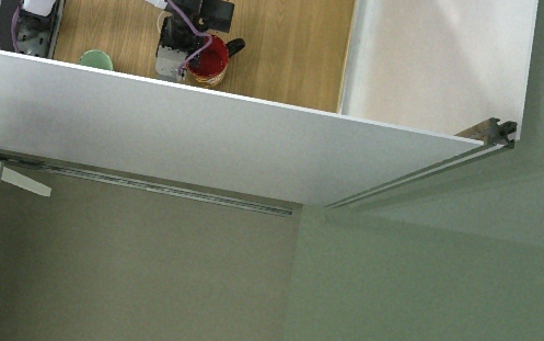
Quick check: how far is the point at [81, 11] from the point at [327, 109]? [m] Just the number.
0.65
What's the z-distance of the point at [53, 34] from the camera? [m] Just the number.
1.64
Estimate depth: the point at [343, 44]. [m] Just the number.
1.72
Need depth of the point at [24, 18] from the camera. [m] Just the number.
1.49
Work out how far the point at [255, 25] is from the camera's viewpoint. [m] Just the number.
1.70
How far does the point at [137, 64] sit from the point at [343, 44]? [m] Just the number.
0.51
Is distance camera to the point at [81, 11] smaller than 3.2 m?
yes
